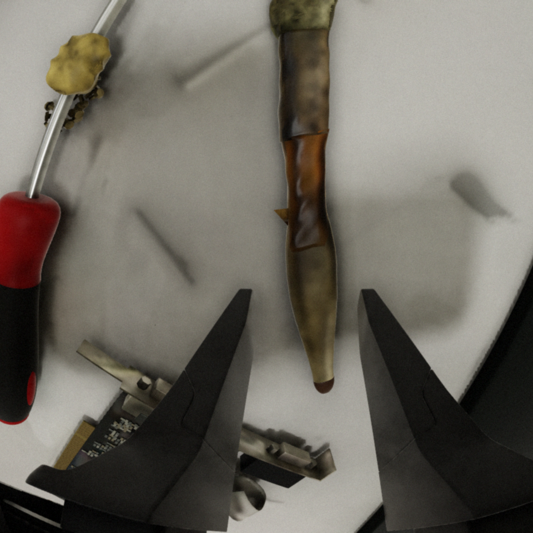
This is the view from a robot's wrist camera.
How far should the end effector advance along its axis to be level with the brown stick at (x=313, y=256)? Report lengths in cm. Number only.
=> 1.4
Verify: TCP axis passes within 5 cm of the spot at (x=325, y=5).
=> no
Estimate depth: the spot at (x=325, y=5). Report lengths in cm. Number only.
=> 8.0
